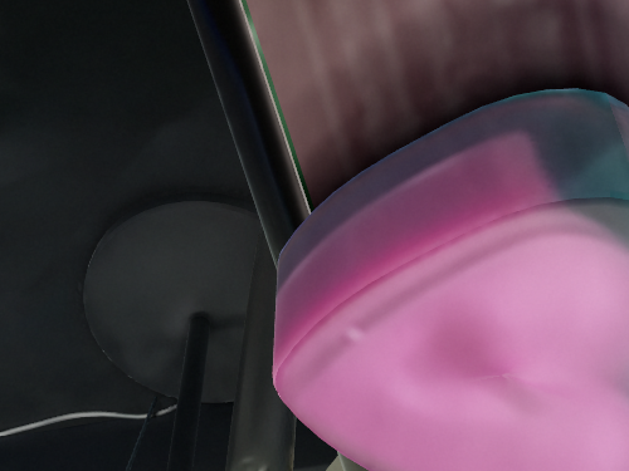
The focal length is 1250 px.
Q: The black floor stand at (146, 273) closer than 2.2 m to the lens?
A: yes
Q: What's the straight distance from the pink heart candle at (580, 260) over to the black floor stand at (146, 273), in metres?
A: 1.345 m
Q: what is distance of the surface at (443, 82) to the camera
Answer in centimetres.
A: 14.2 cm
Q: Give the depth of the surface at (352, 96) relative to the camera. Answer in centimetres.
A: 14.4 cm
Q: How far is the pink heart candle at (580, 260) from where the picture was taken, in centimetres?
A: 12.5 cm
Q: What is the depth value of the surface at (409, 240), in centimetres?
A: 12.8 cm
